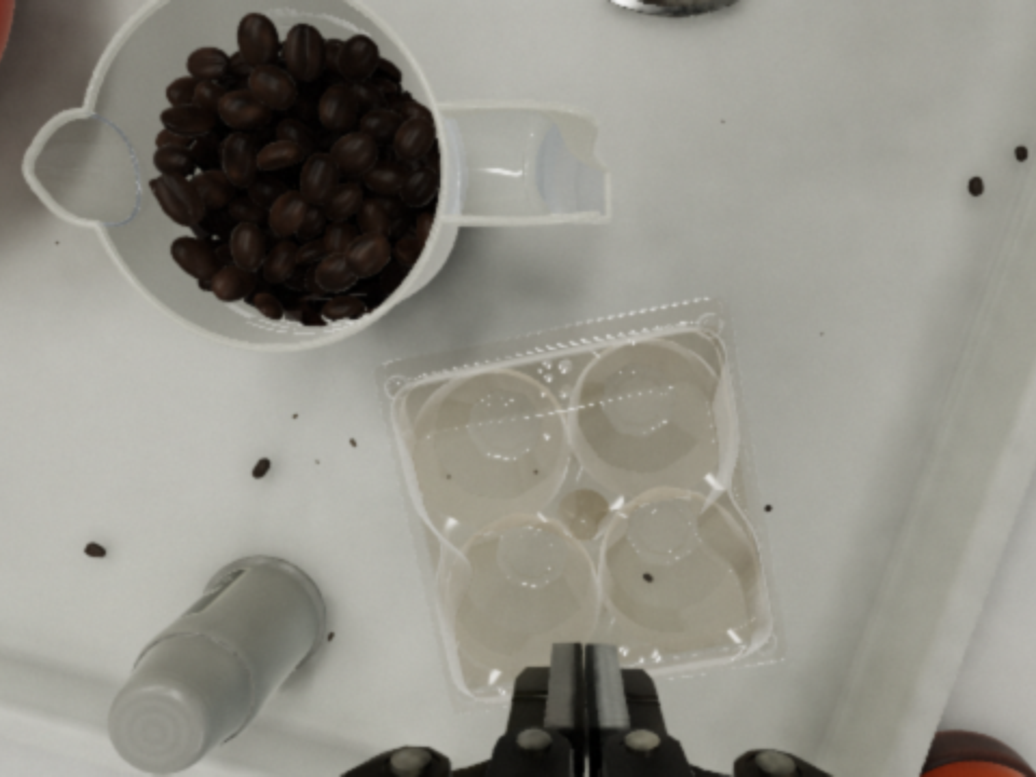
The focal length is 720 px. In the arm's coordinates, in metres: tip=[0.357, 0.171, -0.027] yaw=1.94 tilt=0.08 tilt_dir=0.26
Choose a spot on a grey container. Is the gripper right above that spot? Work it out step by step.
Grey container: pixel (264, 642)
Spot straight below the gripper: (580, 619)
Error right in the image ≈ -0.098 m
Error up in the image ≈ -0.023 m
Image right, in the arm's axes = (cos(yaw), sin(yaw)) = (cos(1.94), sin(1.94)) = (-0.361, 0.933)
Image up, in the arm's axes = (-sin(yaw), cos(yaw)) = (-0.933, -0.361)
Move = error right · image right + error up · image up = -0.098 · (-0.361, 0.933) + (-0.023) · (-0.933, -0.361) = (0.057, -0.083) m
Goal = tip + move = (0.357, 0.171) + (0.057, -0.083) = (0.414, 0.088) m
Distance to move = √(0.057² + (-0.083)²) = 0.101 m
Lined up (within 0.02 m)? 0.101 ≥ 0.02, so no
